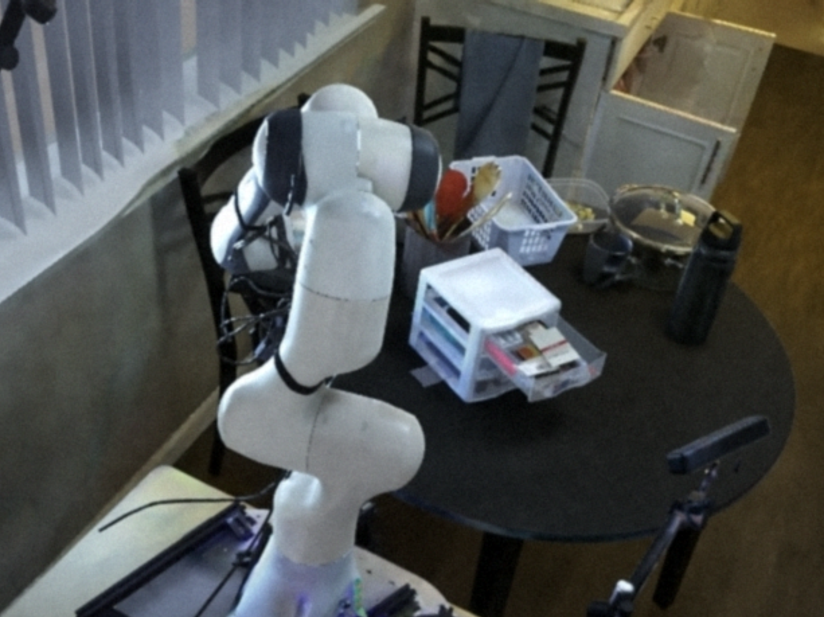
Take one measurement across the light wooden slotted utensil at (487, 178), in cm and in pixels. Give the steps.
Actual size ≈ 7.8 cm
Opposite edges: (474, 198), (497, 164)
Size in the image = √((497 − 474)² + (198 − 164)²) = 41 px
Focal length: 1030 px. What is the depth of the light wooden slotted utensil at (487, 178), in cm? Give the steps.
Distance = focal length × actual size / size in the image = 1030 × 7.8 / 41 = 196.0 cm
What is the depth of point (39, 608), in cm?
147.5
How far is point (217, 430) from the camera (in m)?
2.561
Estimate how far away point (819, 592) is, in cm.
260.8
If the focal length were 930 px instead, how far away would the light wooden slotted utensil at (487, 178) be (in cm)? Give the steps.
Distance = focal length × actual size / size in the image = 930 × 7.8 / 41 = 176.9 cm
